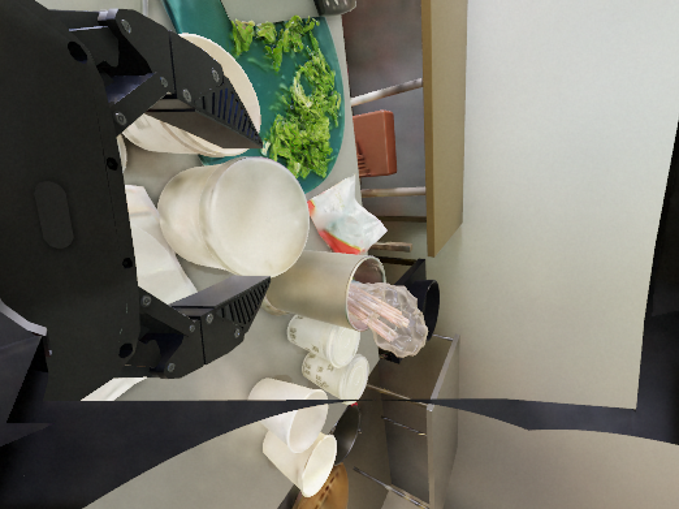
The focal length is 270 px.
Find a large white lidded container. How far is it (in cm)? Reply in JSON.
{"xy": [182, 228], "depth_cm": 24.8}
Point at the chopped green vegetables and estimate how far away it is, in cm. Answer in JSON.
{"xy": [302, 152], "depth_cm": 41.2}
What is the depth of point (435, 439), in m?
1.586
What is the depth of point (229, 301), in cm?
14.1
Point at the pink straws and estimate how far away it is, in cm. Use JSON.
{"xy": [410, 333], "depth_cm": 31.3}
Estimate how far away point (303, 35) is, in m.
0.404
